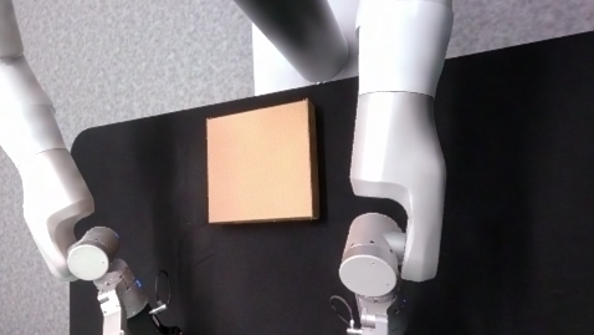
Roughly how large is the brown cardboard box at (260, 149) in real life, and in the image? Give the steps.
Real size ≈ 19.9 cm
Edge pixels: (259, 109), (264, 221)
Size in pixels = √((264 - 259)² + (221 - 109)²) = 112 px
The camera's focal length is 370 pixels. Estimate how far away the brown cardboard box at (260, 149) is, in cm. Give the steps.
Depth = focal length · real size / size in pixels = 370 · 19.9 / 112 = 65.7 cm
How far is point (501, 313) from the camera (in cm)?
53.5
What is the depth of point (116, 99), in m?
1.893
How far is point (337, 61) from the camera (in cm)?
109.1
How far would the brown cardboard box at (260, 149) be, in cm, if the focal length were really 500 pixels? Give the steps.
Depth = focal length · real size / size in pixels = 500 · 19.9 / 112 = 88.8 cm
